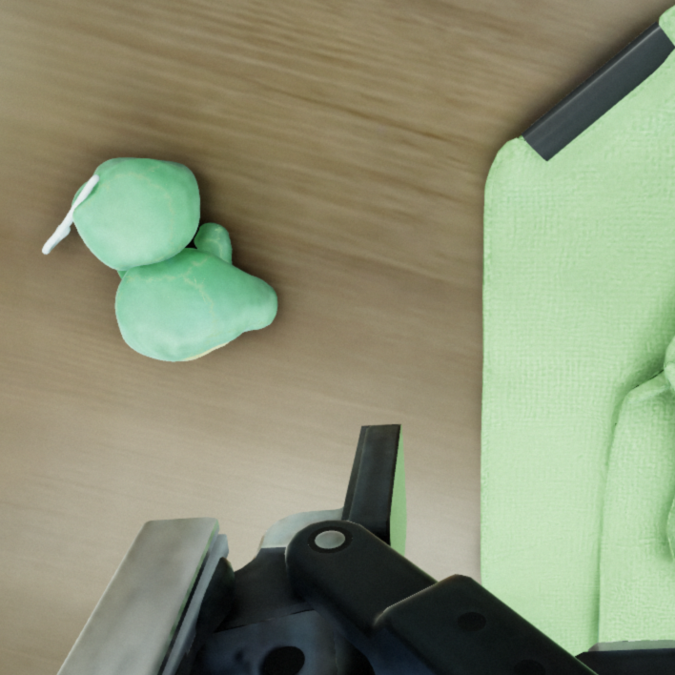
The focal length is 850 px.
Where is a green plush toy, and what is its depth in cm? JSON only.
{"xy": [142, 194], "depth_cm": 24.7}
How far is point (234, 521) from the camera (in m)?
0.336
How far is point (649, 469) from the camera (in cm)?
30.8
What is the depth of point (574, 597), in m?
0.341
